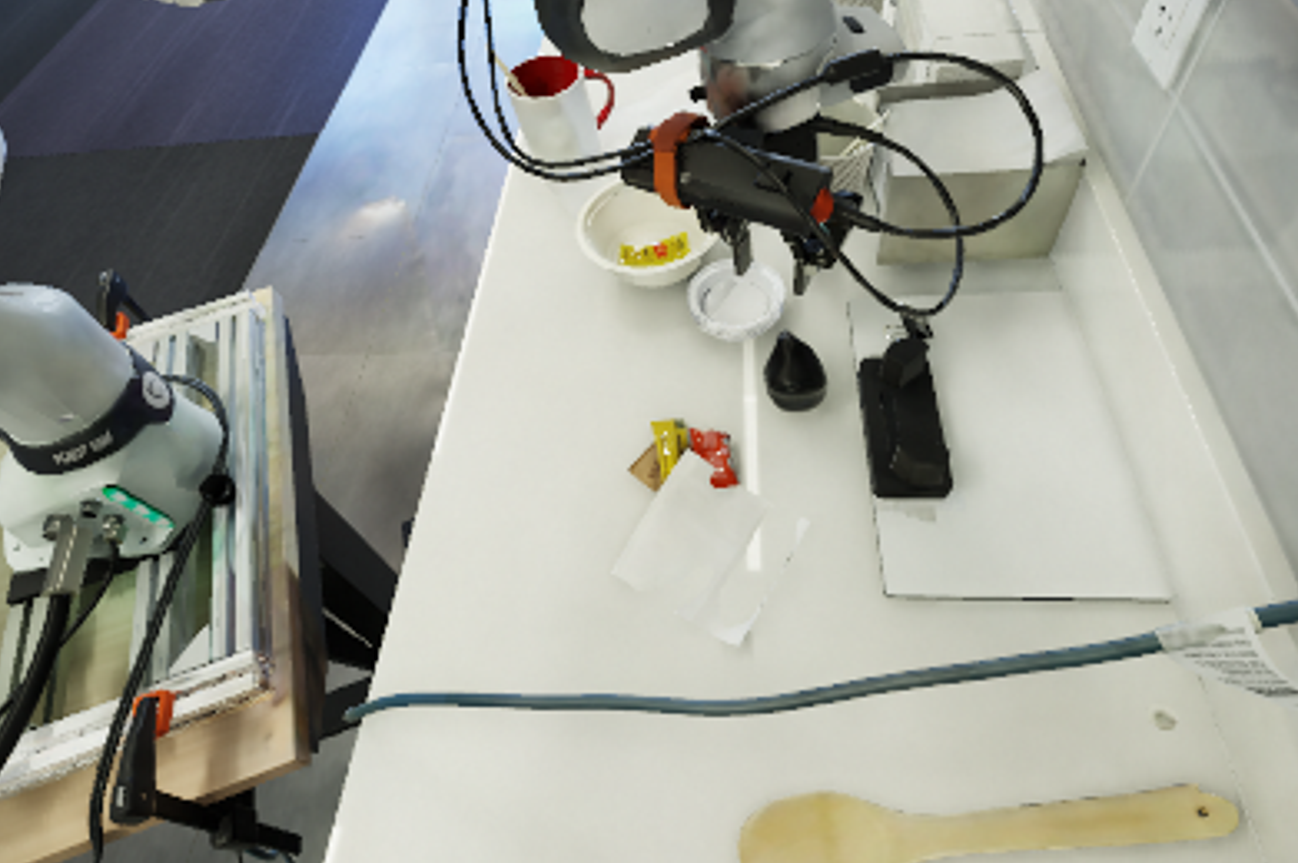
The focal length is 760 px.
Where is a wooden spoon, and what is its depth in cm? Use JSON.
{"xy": [821, 828], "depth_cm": 48.8}
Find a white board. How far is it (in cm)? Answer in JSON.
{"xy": [1047, 463], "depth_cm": 61.3}
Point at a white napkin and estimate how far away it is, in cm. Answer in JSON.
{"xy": [705, 539], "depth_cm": 61.5}
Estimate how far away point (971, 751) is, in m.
0.504
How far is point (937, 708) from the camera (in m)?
0.522
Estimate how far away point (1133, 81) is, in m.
0.614
